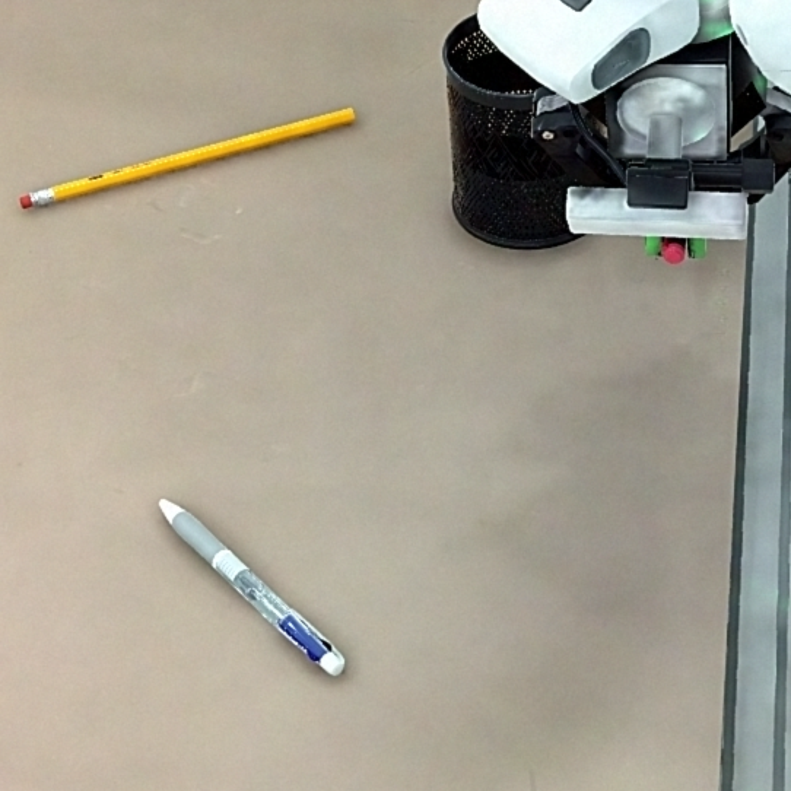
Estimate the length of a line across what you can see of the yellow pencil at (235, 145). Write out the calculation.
Physical span ≈ 18.6 cm
Endpoints: (20, 203), (354, 114)
Apparent span = sqrt((354 - 20)^2 + (203 - 114)^2) = 346 px
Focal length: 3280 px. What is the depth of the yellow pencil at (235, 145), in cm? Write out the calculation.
Distance from the camera = focal length * physical span / apparent span = 3280 * 18.6 / 346 = 176.3 cm
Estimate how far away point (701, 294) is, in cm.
165.8
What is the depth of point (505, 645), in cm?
147.3
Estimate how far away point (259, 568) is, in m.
1.516
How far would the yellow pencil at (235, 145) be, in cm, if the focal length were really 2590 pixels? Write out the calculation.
Distance from the camera = focal length * physical span / apparent span = 2590 * 18.6 / 346 = 139.2 cm
